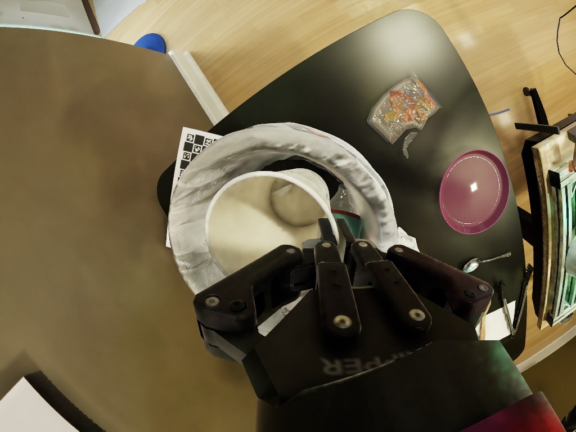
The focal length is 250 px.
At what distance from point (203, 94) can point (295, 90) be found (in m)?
0.873

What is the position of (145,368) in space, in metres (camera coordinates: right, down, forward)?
(-0.278, 0.298, 0.373)

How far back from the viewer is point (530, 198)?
446 millimetres

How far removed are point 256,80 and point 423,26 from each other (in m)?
0.939

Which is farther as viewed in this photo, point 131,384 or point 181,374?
point 181,374

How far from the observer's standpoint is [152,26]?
1092 mm

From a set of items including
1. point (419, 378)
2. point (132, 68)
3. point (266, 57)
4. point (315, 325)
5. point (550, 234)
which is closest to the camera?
point (419, 378)

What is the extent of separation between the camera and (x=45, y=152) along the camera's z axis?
1.147 feet

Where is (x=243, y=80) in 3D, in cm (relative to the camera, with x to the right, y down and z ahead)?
(-22.9, -69.1, 114.1)

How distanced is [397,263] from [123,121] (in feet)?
2.625

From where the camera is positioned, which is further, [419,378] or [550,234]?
[550,234]

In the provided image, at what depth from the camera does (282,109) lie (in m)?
0.475

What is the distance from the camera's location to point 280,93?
464 mm

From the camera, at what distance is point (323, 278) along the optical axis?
0.091 metres

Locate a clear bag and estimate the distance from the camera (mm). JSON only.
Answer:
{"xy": [387, 112], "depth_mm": 415}

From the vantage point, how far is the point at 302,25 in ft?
3.223

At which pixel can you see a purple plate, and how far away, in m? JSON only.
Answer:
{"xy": [469, 191], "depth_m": 0.441}

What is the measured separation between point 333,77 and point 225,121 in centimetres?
24.4

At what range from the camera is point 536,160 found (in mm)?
345
